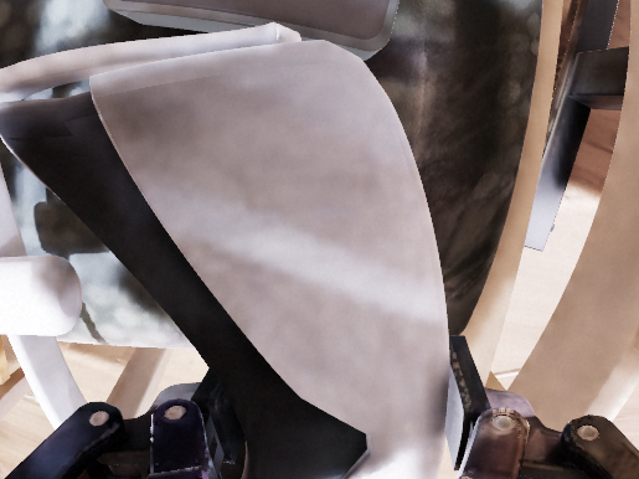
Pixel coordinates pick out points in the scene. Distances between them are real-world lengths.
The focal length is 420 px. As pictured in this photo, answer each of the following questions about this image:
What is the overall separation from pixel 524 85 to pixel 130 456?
0.713ft

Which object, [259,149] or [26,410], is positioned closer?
[259,149]

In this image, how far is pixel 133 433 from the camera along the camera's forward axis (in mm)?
86

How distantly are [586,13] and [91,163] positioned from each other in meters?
0.767

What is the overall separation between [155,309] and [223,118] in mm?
165

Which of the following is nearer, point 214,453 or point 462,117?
point 214,453

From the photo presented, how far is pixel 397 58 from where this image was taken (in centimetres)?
18.0

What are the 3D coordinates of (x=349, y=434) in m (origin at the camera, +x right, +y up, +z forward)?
(0.007, -0.052, 0.105)

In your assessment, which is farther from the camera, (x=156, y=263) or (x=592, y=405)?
(x=592, y=405)

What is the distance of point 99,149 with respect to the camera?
90 millimetres

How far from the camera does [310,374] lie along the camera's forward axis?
94mm

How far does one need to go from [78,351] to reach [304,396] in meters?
0.864

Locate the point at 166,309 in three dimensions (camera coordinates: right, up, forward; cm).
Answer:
(-3.4, -1.5, 8.8)

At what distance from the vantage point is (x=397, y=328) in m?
0.094

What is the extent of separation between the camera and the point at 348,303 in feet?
0.299

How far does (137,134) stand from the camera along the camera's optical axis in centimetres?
8.6

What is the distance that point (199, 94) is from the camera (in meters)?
0.088
